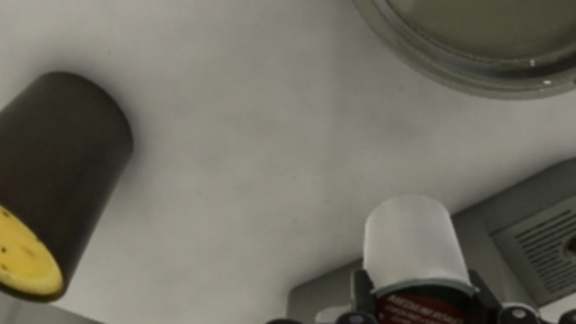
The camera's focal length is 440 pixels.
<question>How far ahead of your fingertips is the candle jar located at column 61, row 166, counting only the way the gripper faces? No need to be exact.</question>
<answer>Approx. 2 centimeters.</answer>
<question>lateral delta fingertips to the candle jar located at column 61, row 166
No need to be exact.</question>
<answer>Estimate: 16 centimeters left.</answer>
